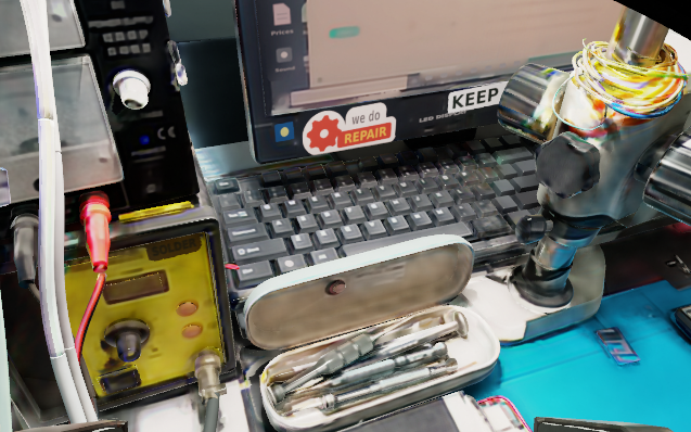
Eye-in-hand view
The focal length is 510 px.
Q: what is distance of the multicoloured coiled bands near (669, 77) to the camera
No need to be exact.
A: 0.27 m
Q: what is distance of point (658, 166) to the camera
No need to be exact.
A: 0.28 m
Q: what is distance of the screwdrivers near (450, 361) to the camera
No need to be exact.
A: 0.33 m
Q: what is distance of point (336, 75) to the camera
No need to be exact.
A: 0.35 m
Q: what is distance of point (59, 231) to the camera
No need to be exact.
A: 0.14 m
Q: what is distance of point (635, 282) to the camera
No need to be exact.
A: 0.43 m
